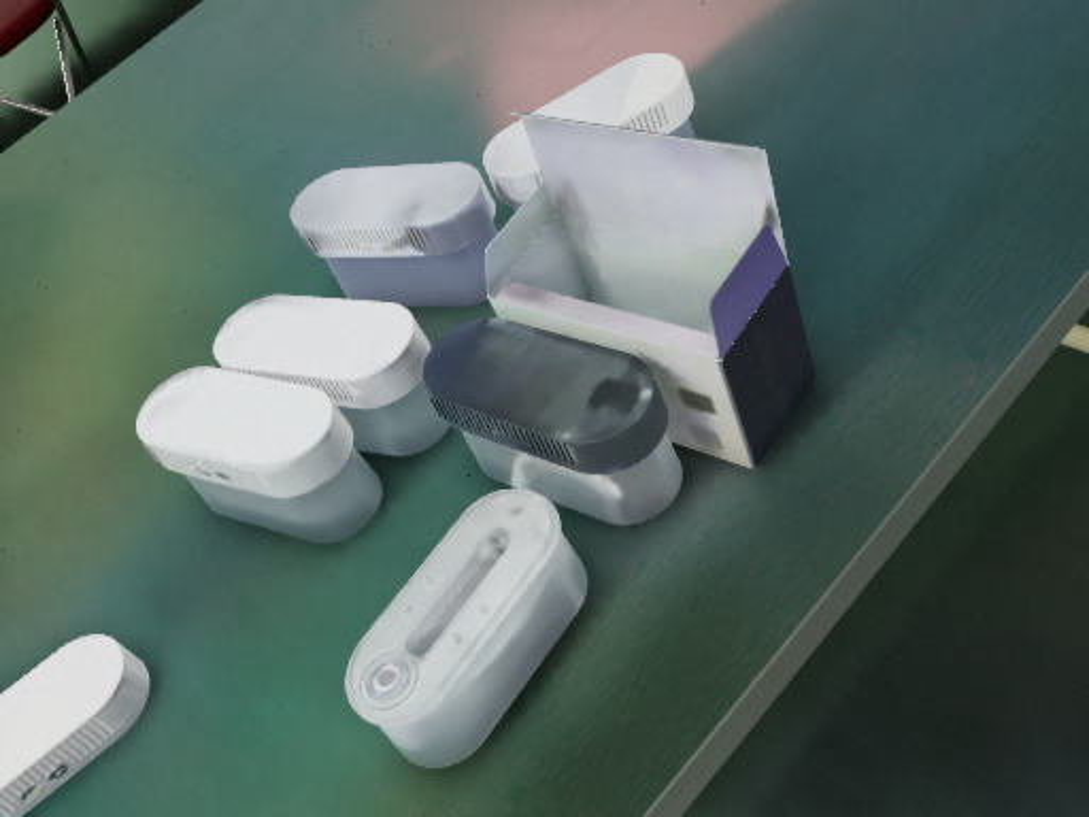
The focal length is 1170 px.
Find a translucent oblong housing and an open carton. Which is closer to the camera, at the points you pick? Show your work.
Translucent oblong housing: at (477, 669), depth ≈ 63.2 cm
Open carton: at (658, 239), depth ≈ 73.1 cm
Depths: 63.2 < 73.1
Closer: translucent oblong housing
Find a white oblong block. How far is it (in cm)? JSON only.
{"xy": [71, 728], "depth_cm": 72.0}
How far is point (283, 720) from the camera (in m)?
0.709
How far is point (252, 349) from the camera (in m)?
0.813
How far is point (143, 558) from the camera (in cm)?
84.2
